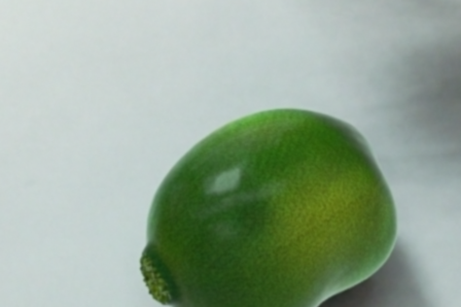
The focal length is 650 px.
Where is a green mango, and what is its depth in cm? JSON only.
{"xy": [257, 268], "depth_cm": 17.1}
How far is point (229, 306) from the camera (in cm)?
17.5
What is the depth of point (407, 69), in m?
0.337
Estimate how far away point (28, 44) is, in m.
0.415
